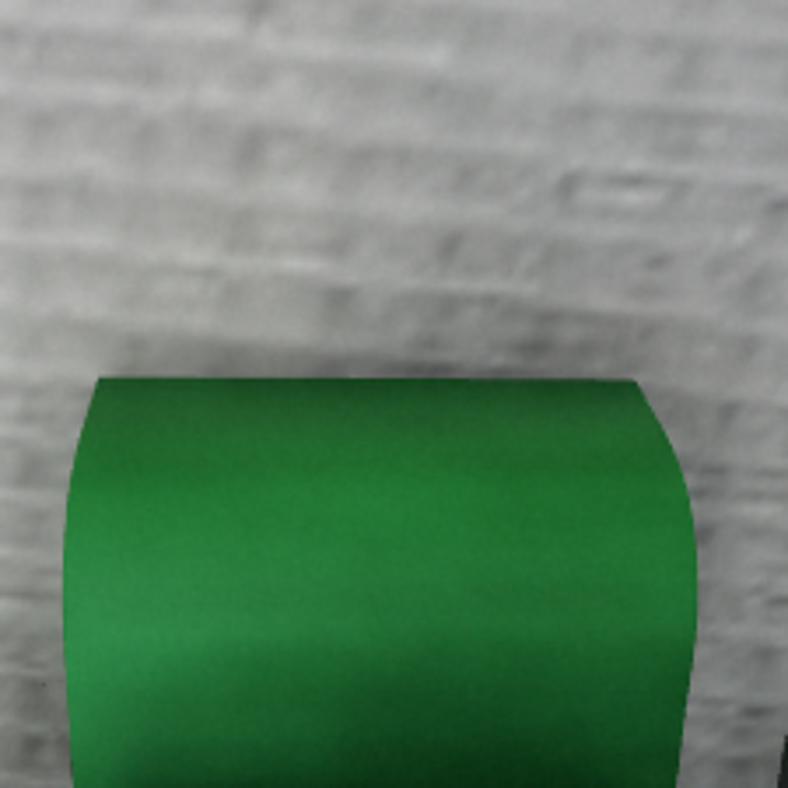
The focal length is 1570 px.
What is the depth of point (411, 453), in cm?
16.3
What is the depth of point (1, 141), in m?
0.17
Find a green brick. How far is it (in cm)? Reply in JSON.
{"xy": [260, 747], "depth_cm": 16.1}
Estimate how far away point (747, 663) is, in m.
0.20
